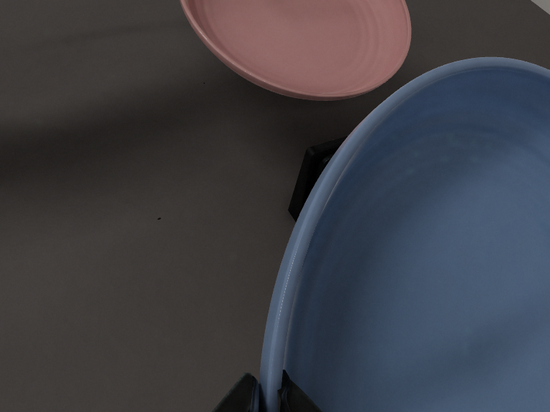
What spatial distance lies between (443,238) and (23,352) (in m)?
0.294

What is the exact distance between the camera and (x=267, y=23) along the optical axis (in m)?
0.429

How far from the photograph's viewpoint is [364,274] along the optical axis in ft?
0.505

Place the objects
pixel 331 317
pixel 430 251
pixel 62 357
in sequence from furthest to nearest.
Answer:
pixel 62 357
pixel 430 251
pixel 331 317

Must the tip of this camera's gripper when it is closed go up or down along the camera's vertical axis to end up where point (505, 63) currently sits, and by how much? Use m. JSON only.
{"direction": "up", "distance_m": 0.087}

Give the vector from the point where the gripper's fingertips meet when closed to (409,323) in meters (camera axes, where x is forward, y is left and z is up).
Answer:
(0.041, -0.042, 0.009)

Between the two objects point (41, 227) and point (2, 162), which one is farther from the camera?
point (2, 162)

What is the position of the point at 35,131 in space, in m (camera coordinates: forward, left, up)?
(0.466, 0.216, 0.067)

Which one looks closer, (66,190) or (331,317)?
(331,317)

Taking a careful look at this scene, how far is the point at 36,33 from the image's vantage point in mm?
550

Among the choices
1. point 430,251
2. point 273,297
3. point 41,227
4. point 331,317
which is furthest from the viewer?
point 41,227

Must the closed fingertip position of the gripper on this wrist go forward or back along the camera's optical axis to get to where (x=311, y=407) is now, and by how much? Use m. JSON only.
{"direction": "back", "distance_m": 0.020}

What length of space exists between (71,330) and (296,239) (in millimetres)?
294

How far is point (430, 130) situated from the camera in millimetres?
170

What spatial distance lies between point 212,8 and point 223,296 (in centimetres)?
22.6

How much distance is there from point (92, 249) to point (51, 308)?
5.5 centimetres

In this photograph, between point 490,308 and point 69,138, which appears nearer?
point 490,308

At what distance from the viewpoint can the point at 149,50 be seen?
56.0 centimetres

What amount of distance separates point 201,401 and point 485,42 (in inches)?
21.89

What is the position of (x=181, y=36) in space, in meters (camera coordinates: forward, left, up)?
(0.584, 0.104, 0.190)

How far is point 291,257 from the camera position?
11.4 centimetres

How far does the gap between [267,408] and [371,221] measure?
0.231 feet

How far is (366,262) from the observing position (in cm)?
15.5

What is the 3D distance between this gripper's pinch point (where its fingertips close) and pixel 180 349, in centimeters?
25.9

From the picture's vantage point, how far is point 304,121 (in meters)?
0.526

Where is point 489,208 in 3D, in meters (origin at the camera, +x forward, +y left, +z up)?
(0.187, -0.075, -0.001)

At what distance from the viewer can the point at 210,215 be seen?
1.435ft
